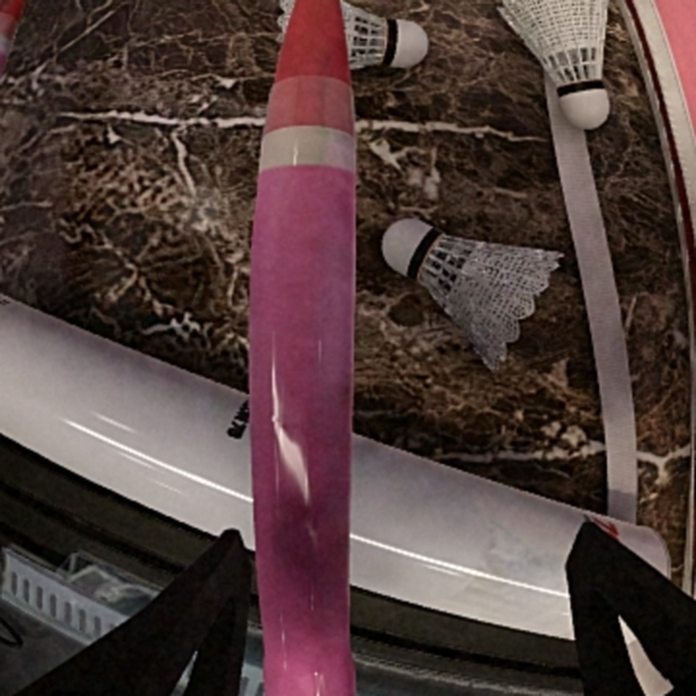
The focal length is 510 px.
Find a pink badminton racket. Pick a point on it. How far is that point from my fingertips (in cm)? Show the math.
Where the fingertips would meet: at (410, 555), depth ≈ 10.3 cm
Pink badminton racket: at (292, 517), depth ≈ 11.7 cm
Forward = object depth − fingertip depth = 11.7 − 10.3 = 1.4 cm
Right of the fingertips ≈ -2.8 cm
Down from the fingertips ≈ -0.4 cm
Straight-line distance = √(forward² + right² + down²) = √(1.4² + (-2.8)² + (-0.4)²) = 3.2 cm
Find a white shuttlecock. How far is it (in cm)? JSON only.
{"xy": [424, 246], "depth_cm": 21.7}
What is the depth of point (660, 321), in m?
0.25
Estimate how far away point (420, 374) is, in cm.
24.9
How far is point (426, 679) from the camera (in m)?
0.26
